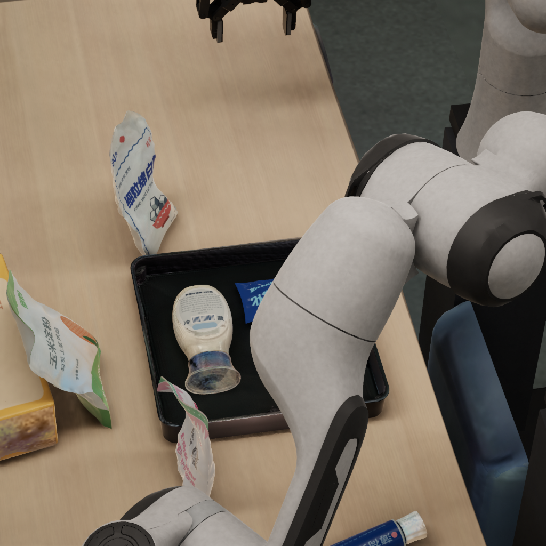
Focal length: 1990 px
(1) Find the depth of the surface at (33, 215). Answer in m. Use a full sentence.
Solution: In this image, the depth of the surface at (33, 215) is roughly 2.58 m.
(2) How far is the white sugar bag @ (136, 140) from the surface at (33, 215), in m? Use a full sentence.
Solution: The direct distance between the white sugar bag @ (136, 140) and the surface at (33, 215) works out to 0.20 m.
(3) Between the squeeze bottle @ (201, 322) and the surface at (69, 61), which is nearer the lens? Use a full sentence.
Solution: When the surface at (69, 61) and the squeeze bottle @ (201, 322) are compared by distance to the camera, the closer is the squeeze bottle @ (201, 322).
(4) Is the surface at (215, 67) further away from the camera than the surface at (269, 356)? True or false?
Solution: True.
(5) At what distance from the camera does the white sugar bag @ (136, 140) appear, in m? Use a full sentence.
Solution: The estimated depth of the white sugar bag @ (136, 140) from the camera is 2.47 m.
(6) What's the camera's distance to the surface at (287, 456), in m? Use a full sentence.
Solution: The surface at (287, 456) lies at roughly 2.32 m from the camera.
(7) What's the straight distance from the surface at (249, 415) over to the surface at (269, 356), in m? Use a full sentence.
Solution: The straight-line distance between the surface at (249, 415) and the surface at (269, 356) is 0.52 m.
(8) How far into the scene is the surface at (263, 243), counting from the camera, in m? Use a full sentence.
Solution: The surface at (263, 243) sits 2.50 m from the camera.
